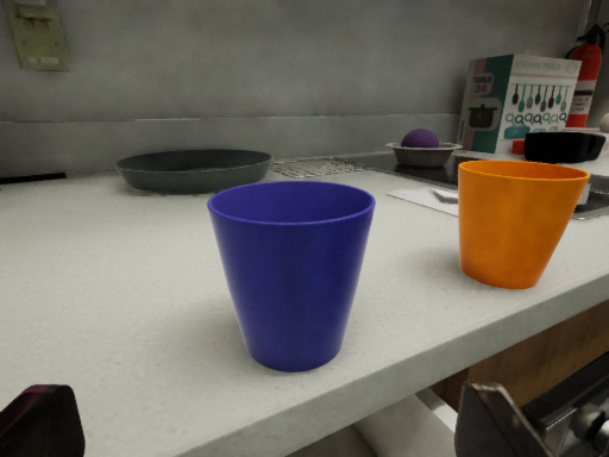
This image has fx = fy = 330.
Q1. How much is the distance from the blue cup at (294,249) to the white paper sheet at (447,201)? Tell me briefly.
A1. Best guess: 0.363 meters.

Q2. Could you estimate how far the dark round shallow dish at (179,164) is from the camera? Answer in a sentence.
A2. The depth is 0.660 meters.

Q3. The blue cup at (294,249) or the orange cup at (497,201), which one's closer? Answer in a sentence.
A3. That's the blue cup.

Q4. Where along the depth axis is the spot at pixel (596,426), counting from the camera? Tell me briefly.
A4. Estimated at 0.342 meters.

